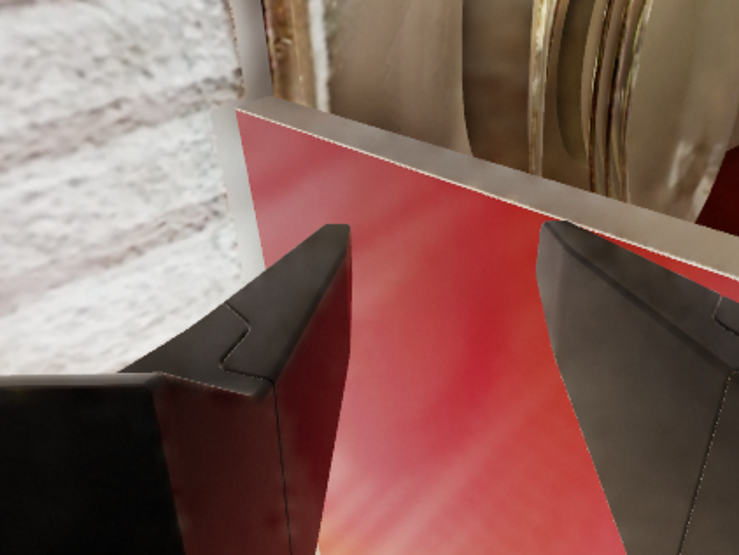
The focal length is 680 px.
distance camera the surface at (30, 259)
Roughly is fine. Approximately 28cm.
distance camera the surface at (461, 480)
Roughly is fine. Approximately 27cm.
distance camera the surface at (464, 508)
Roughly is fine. Approximately 28cm.
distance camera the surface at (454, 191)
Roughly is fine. Approximately 20cm.
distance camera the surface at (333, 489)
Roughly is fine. Approximately 37cm.
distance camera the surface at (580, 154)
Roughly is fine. Approximately 34cm.
